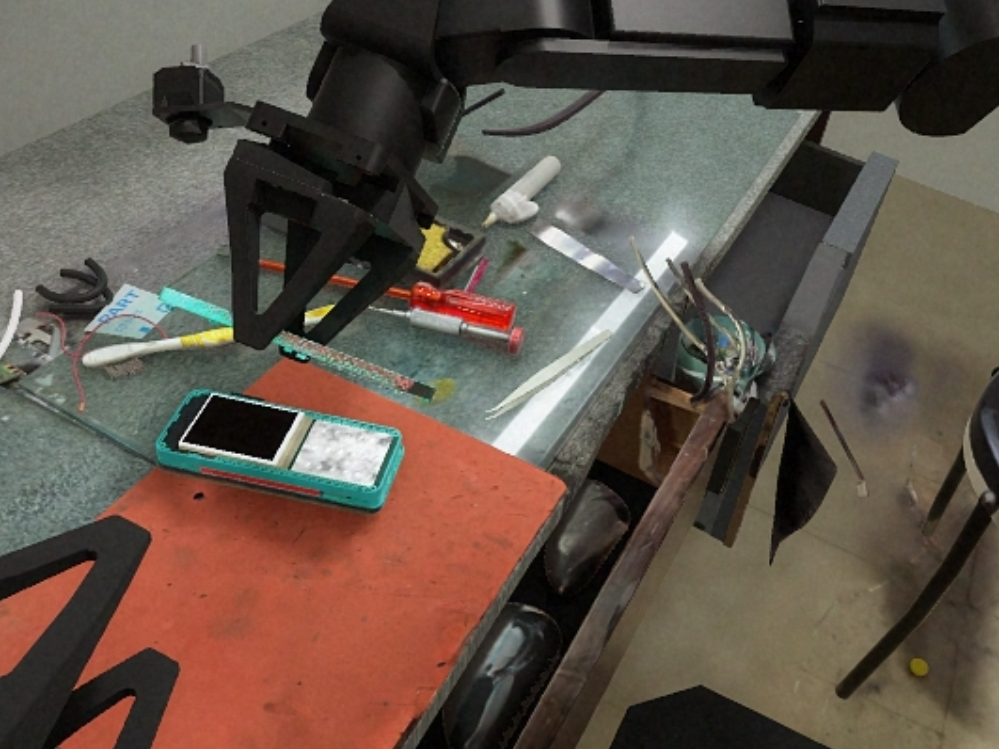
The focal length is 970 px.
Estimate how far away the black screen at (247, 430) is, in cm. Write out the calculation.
True span ~ 5.3 cm
Edges: (195, 419), (289, 439)
Span in the image = sqrt((289 - 195)**2 + (439 - 419)**2) = 96 px
Distance = focal length * true span / span in the image = 970 * 5.3 / 96 = 53.6 cm
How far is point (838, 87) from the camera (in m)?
0.530
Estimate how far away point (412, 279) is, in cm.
68.6
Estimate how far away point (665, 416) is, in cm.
73.9
